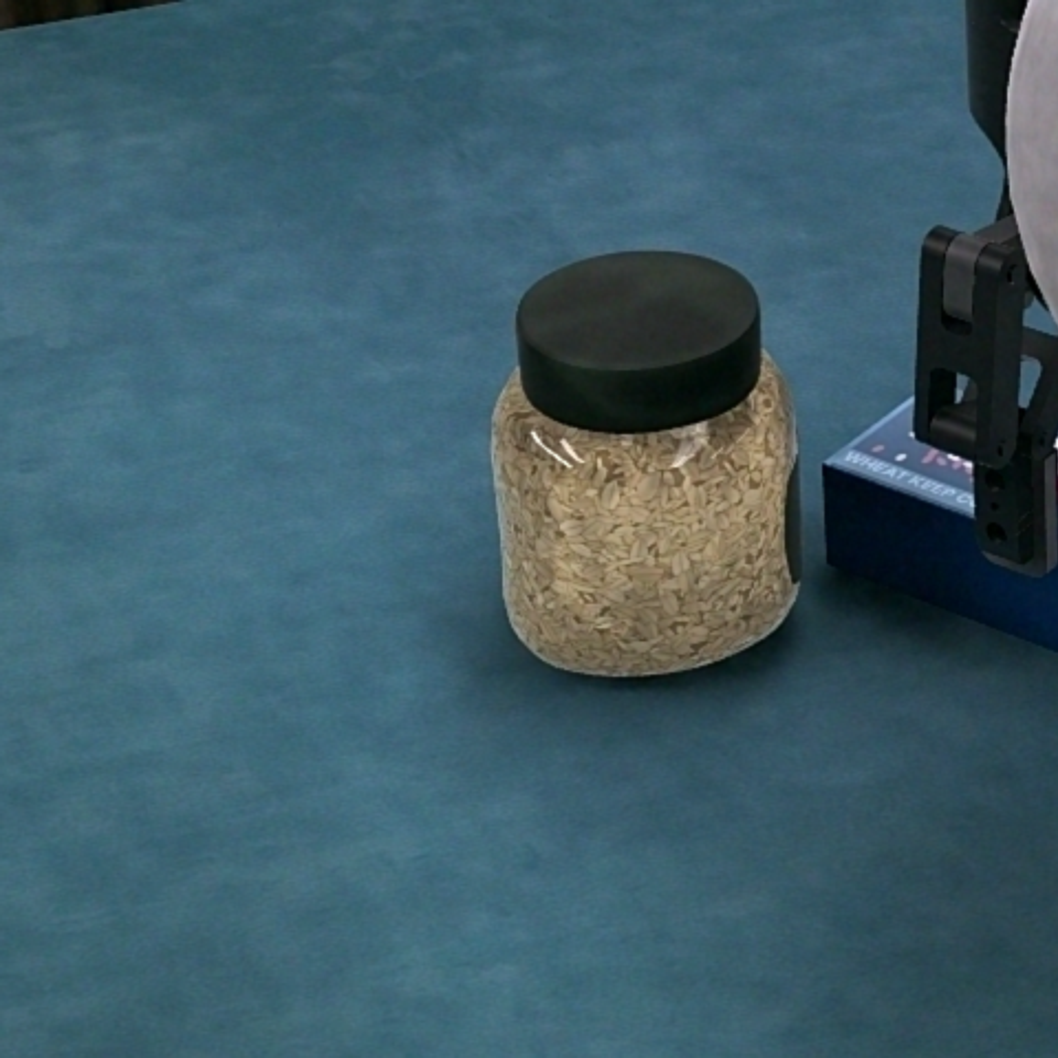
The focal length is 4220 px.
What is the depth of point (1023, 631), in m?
1.155
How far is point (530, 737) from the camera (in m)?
1.132
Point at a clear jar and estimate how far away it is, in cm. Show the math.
Position in the image: (726, 567)
Edges: (500, 528), (799, 504)
Size in pixels = sqrt((799 - 500)^2 + (528 - 504)^2) = 300 px
Real size ≈ 8.1 cm
Depth = focal length * real size / size in pixels = 4220 * 8.1 / 300 = 113.9 cm
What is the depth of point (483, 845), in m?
1.092
